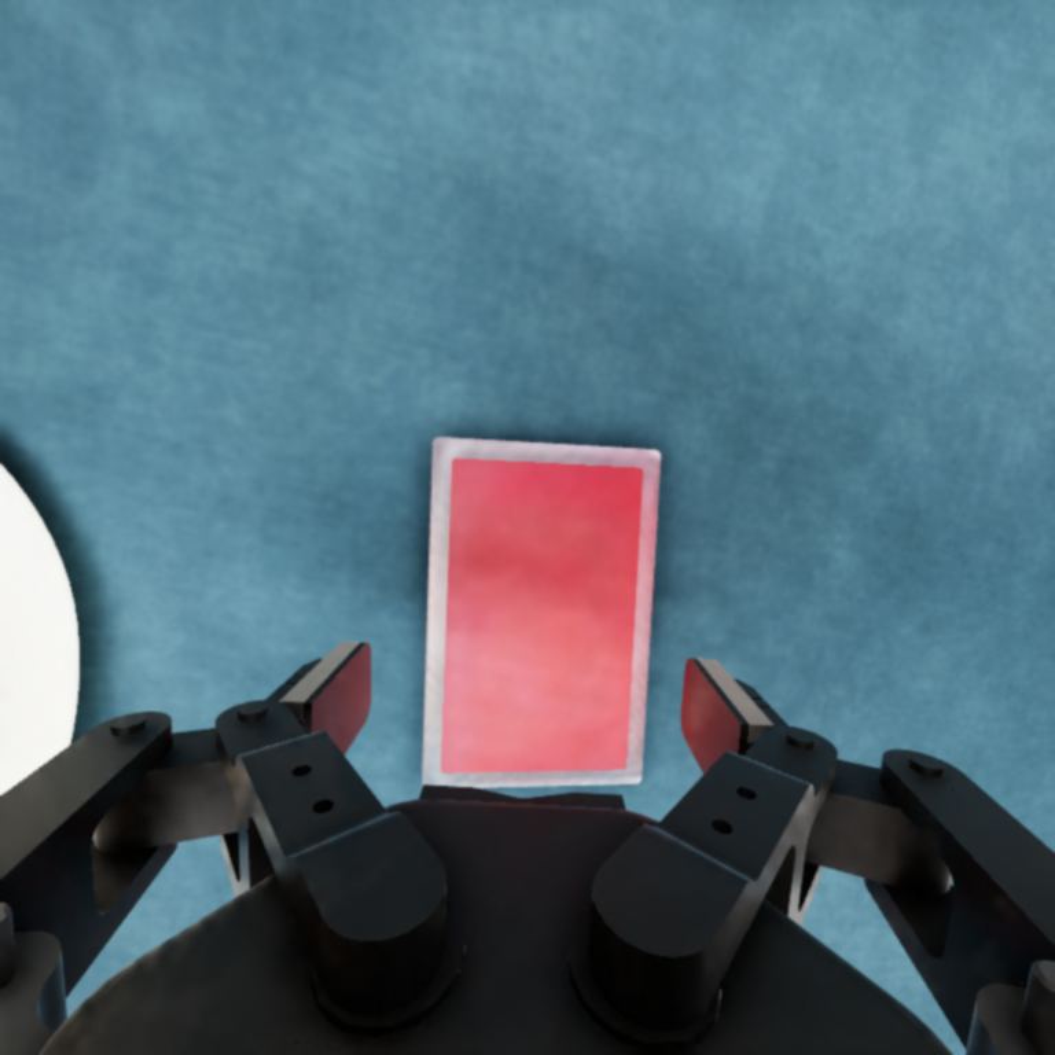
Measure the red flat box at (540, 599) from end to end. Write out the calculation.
Physical size ≈ 12.6 cm
Opposite edges: (534, 786), (546, 443)
Size in the image = sqrt((546 - 534)^2 + (786 - 443)^2) = 343 px
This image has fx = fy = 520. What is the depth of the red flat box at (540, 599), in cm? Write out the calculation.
Depth = focal length * physical size / size in the image = 520 * 12.6 / 343 = 19.1 cm
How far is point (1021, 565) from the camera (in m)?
0.219
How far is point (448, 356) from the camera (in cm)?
17.7
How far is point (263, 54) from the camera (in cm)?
15.8
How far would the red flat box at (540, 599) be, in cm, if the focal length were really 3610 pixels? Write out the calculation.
Depth = focal length * physical size / size in the image = 3610 * 12.6 / 343 = 132.6 cm
